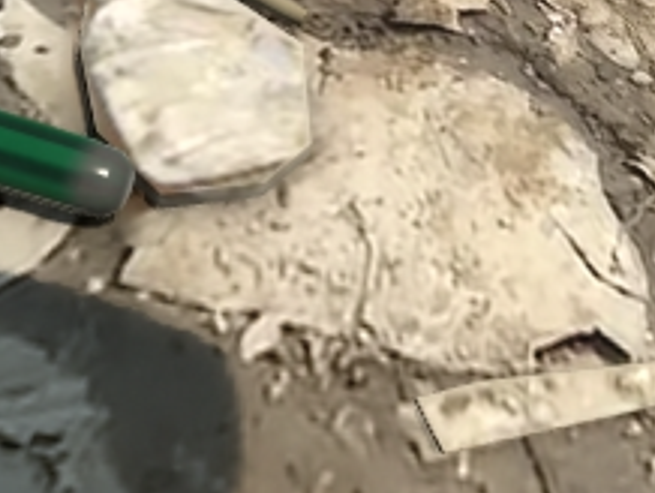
The camera's distance to the point at (x=184, y=226) comes out to 21.0 cm.
Going straight from the point at (x=184, y=226) to the point at (x=136, y=275) covers 2.1 cm.
The camera sees the point at (x=401, y=196) at a depth of 23.3 cm.
The real-world distance between the point at (x=365, y=449) and the point at (x=401, y=196) is approximately 9.0 cm.
The point at (x=365, y=449) lies at roughly 18.5 cm from the camera.
The estimated depth of the point at (x=392, y=121) from the camera is 25.1 cm.
